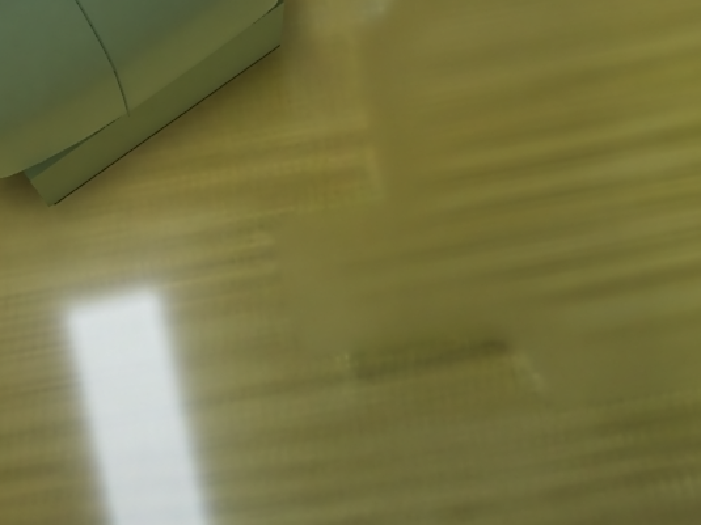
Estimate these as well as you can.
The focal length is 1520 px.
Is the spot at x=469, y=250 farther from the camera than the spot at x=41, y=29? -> Yes
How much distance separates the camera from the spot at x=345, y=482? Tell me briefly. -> Estimated at 9.6 inches.
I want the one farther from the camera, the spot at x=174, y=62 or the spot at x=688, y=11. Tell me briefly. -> The spot at x=688, y=11 is the more distant one.
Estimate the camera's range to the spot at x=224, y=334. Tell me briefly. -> Maybe 9.7 inches.
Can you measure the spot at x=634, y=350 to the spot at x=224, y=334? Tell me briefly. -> Approximately 2.6 inches.
